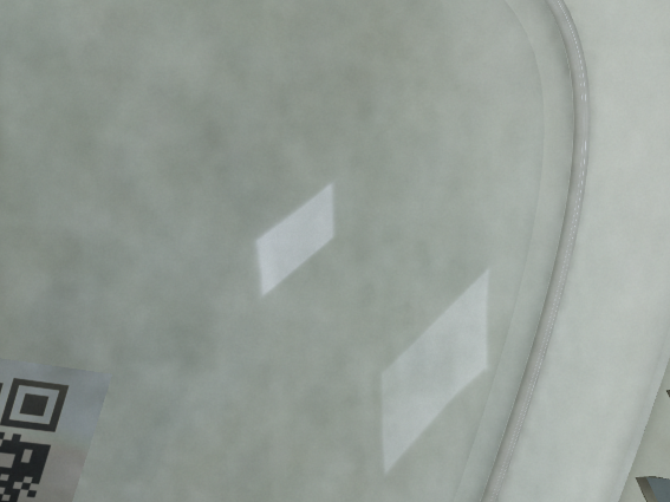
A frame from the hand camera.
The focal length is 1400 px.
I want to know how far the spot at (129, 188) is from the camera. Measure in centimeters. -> 14.0
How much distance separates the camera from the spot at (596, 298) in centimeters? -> 16.9
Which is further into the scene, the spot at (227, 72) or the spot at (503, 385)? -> spot at (503, 385)
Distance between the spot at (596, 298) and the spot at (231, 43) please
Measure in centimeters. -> 5.7
